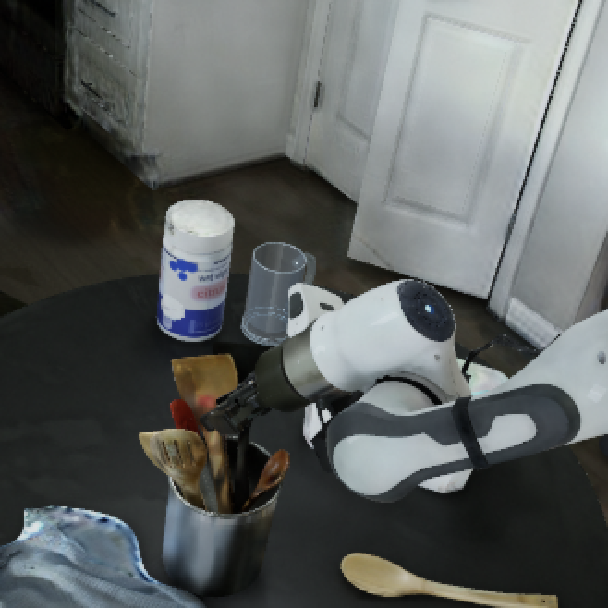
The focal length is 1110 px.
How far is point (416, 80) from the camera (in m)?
3.06
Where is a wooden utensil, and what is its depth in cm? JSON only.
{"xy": [185, 475], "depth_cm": 129.9}
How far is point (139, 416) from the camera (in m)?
1.67
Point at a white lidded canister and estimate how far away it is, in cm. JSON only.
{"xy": [194, 311], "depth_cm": 178.3}
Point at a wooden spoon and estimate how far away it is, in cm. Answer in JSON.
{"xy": [372, 575], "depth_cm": 148.6}
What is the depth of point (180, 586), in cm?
142.8
